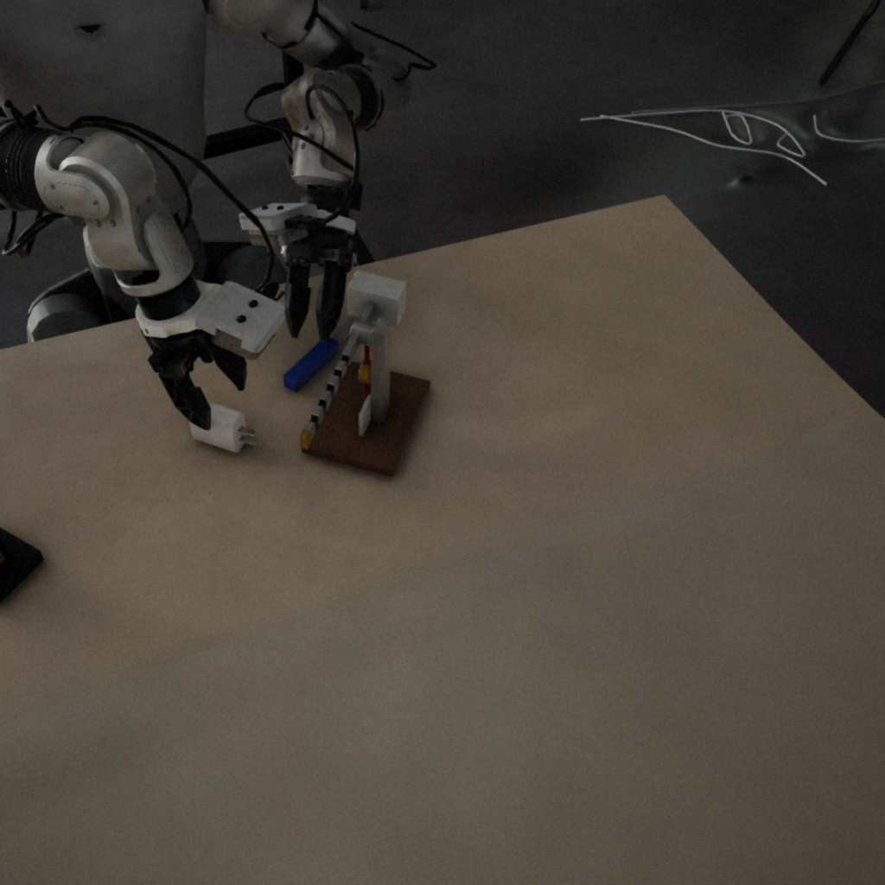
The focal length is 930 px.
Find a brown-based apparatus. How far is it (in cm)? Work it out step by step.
Position in the image: (359, 399)
Edges: (348, 464), (406, 281)
Size in the image = √((406 − 348)² + (464 − 281)²) = 192 px
Physical size ≈ 17.5 cm
Distance = focal length × physical size / size in the image = 930 × 17.5 / 192 = 84.8 cm
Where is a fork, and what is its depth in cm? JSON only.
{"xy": [304, 372], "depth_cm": 91.6}
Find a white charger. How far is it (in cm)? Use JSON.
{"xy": [232, 428], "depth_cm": 83.6}
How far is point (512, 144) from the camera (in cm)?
263.3
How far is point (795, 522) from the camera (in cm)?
85.7
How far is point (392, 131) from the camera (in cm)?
263.6
